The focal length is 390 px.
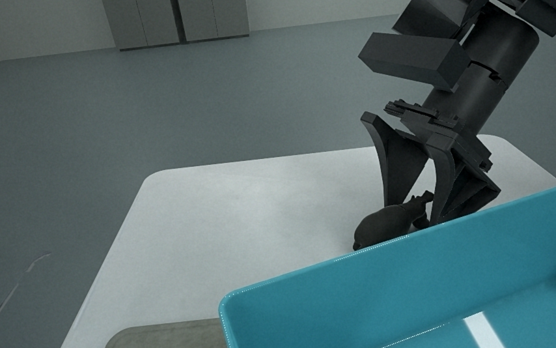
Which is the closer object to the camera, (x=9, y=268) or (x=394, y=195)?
(x=394, y=195)

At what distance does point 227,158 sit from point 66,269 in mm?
1025

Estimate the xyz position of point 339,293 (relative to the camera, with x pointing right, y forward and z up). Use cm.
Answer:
(4.2, 26.1, -8.1)

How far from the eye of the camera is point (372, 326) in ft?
0.93

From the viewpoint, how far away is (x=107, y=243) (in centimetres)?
165.8

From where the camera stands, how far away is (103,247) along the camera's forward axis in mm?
1632

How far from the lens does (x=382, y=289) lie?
273 millimetres

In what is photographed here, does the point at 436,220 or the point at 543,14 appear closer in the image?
the point at 543,14

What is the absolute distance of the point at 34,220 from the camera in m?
1.88

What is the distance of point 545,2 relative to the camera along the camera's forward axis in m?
0.30

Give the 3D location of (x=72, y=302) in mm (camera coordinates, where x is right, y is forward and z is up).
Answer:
(-733, 1372, -460)

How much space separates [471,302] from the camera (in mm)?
312

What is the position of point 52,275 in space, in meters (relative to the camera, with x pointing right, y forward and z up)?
(-0.884, 1.509, -0.400)

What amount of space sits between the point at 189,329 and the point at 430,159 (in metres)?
0.40

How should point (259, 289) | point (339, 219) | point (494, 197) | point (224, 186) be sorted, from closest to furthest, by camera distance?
point (259, 289) < point (494, 197) < point (339, 219) < point (224, 186)

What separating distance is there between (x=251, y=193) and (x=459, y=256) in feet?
0.97

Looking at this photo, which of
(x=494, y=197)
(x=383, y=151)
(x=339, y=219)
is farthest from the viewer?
(x=339, y=219)

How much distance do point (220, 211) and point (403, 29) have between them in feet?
0.96

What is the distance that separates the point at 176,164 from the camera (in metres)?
2.25

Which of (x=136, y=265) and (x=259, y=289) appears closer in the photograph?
(x=259, y=289)

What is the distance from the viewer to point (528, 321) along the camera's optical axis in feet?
1.00

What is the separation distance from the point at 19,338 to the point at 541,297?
4.864 feet

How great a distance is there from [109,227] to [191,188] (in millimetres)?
1389
